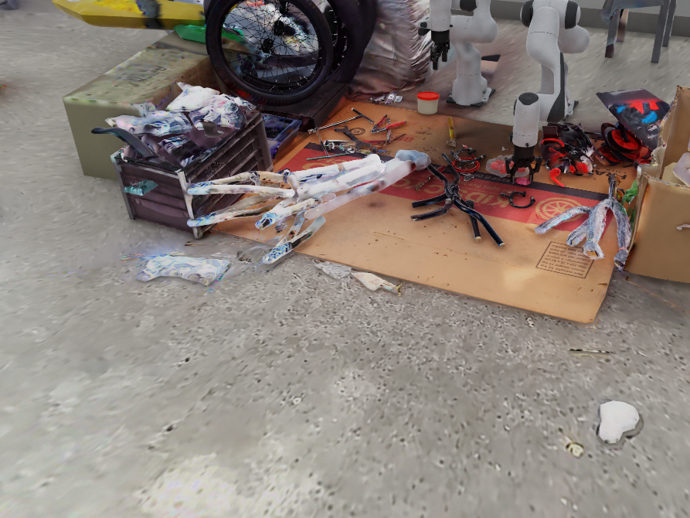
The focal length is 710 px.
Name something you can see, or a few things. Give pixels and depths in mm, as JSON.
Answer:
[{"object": "spoked bicycle wheel", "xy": [238, 86], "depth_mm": 3123}]

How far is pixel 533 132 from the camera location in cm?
252.2

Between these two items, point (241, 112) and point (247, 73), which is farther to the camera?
point (247, 73)

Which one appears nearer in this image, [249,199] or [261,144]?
[249,199]

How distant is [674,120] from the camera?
2498 mm

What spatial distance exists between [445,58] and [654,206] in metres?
1.275

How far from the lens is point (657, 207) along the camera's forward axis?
2025 mm

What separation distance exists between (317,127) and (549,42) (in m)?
1.108

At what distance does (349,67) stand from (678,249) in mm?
1913

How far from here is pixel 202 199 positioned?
8.421ft

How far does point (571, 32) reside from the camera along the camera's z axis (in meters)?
2.873

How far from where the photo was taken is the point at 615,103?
283.8 centimetres

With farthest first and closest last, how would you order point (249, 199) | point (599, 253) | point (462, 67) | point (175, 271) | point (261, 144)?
point (462, 67) → point (261, 144) → point (249, 199) → point (175, 271) → point (599, 253)

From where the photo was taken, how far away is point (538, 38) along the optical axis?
2.552 metres

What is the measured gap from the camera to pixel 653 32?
3875 millimetres

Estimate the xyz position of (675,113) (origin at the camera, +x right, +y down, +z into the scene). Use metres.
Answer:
(1.166, -0.514, 2.482)

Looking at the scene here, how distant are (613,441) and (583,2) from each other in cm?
311.9

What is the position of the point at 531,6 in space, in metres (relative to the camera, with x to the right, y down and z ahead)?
(0.701, -0.947, 2.651)
